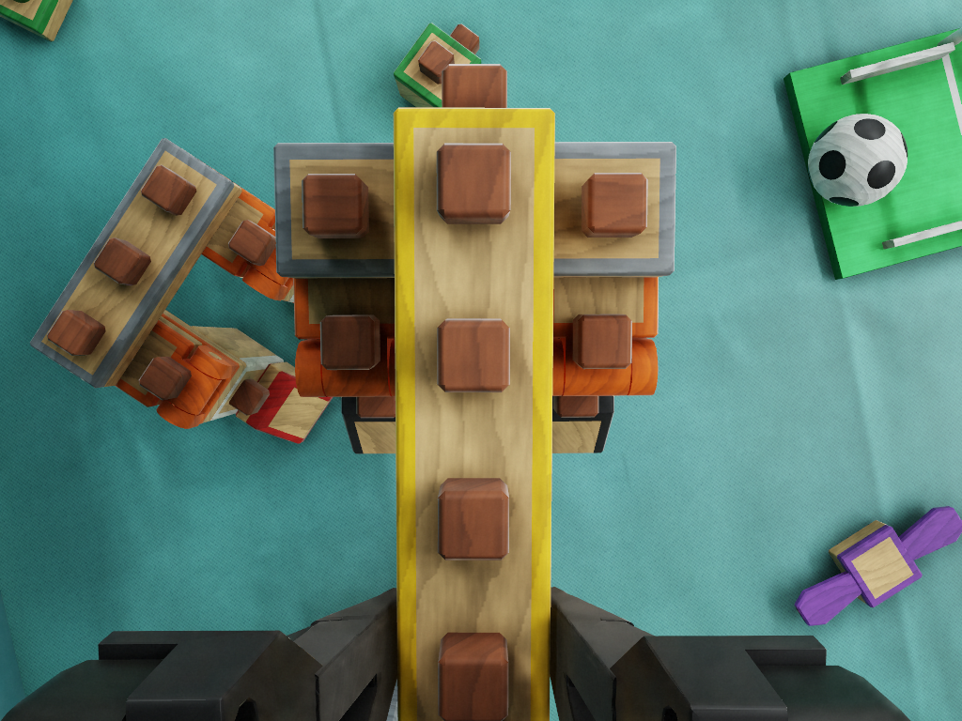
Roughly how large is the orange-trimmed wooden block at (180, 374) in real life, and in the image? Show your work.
True size ≈ 4.3 cm
Endpoints: (140, 347), (222, 402)
Size in pixels = √((222 - 140)² + (402 - 347)²) = 99 px
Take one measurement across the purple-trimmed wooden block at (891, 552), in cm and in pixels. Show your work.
True size ≈ 9.6 cm
Endpoints: (798, 612), (956, 512)
Size in pixels = √((956 - 798)² + (612 - 512)²) = 187 px
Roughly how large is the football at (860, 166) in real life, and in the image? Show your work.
True size ≈ 4.3 cm
Endpoints: (837, 120), (877, 199)
Size in pixels = √((877 - 837)² + (199 - 120)²) = 89 px
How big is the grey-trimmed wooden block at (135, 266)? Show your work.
True size ≈ 9.5 cm
Endpoints: (68, 370), (203, 162)
Size in pixels = √((203 - 68)² + (370 - 162)²) = 248 px
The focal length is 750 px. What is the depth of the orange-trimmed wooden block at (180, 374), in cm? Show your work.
Depth = focal length × true size / size in pixels = 750 × 4.3 / 99 = 32.6 cm
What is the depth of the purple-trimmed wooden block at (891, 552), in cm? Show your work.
Depth = focal length × true size / size in pixels = 750 × 9.6 / 187 = 38.5 cm
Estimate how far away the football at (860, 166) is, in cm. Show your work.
Depth = focal length × true size / size in pixels = 750 × 4.3 / 89 = 36.2 cm
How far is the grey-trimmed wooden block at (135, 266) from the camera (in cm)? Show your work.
Depth = focal length × true size / size in pixels = 750 × 9.5 / 248 = 28.7 cm
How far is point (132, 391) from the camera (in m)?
0.306
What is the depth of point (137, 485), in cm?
40.3
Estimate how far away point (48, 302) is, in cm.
40.0
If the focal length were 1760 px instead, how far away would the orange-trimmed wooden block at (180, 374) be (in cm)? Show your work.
Depth = focal length × true size / size in pixels = 1760 × 4.3 / 99 = 76.4 cm
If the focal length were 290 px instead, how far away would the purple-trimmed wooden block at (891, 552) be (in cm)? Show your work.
Depth = focal length × true size / size in pixels = 290 × 9.6 / 187 = 14.9 cm
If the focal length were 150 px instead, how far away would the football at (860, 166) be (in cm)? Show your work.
Depth = focal length × true size / size in pixels = 150 × 4.3 / 89 = 7.2 cm
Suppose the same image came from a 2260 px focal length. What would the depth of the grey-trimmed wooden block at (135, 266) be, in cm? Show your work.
Depth = focal length × true size / size in pixels = 2260 × 9.5 / 248 = 86.6 cm
